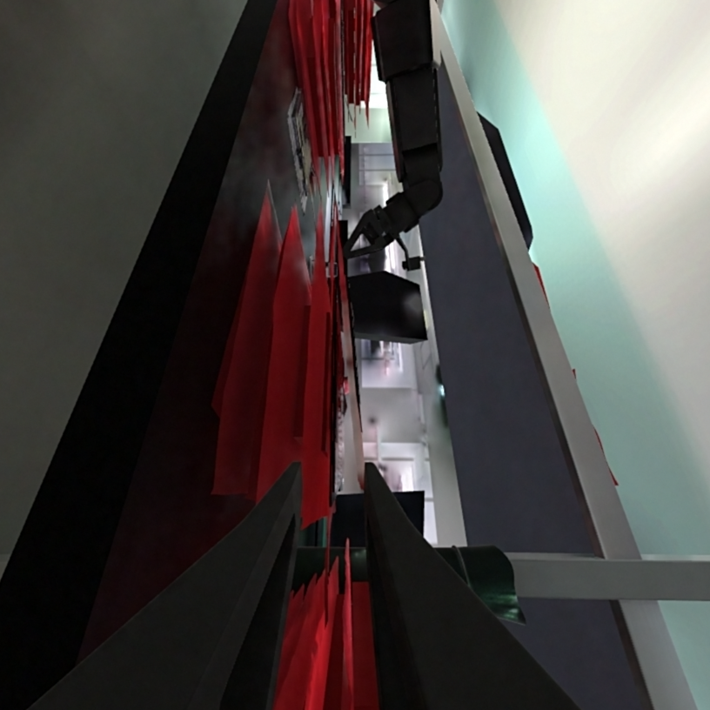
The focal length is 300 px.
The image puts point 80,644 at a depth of 0.100 m.
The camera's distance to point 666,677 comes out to 0.392 m.
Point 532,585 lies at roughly 0.418 m from the camera.
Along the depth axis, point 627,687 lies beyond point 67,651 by 0.352 m.
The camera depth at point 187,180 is 0.177 m.
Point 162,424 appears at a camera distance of 0.131 m.
